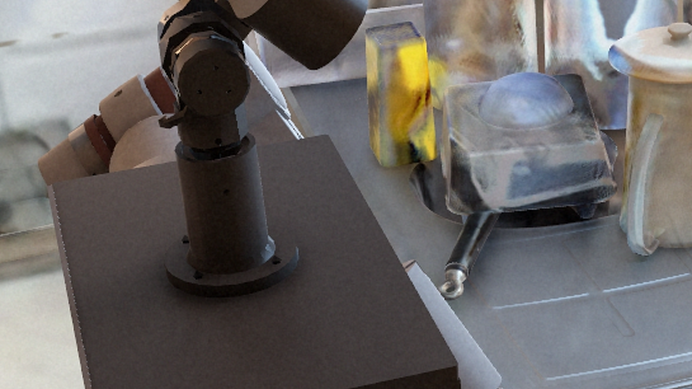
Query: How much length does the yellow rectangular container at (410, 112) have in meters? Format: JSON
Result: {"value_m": 0.18}
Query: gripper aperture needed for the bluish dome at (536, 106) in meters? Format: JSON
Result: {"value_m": 0.11}
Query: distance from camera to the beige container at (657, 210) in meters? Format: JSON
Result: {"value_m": 1.85}
